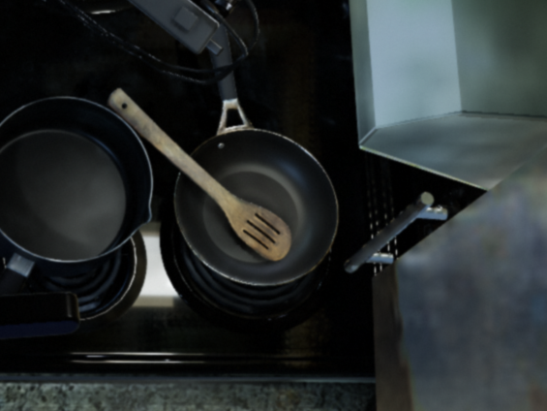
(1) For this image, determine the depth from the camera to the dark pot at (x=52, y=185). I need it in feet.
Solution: 5.6 feet
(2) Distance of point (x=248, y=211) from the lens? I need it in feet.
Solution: 5.7 feet
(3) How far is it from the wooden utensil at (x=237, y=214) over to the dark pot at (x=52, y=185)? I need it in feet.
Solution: 0.8 feet
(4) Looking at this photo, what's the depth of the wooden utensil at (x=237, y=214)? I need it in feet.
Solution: 5.7 feet
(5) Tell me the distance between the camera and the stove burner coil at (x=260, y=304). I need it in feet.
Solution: 5.7 feet
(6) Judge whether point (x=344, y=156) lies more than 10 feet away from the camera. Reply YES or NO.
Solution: NO
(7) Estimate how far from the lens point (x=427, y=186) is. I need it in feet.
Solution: 5.5 feet
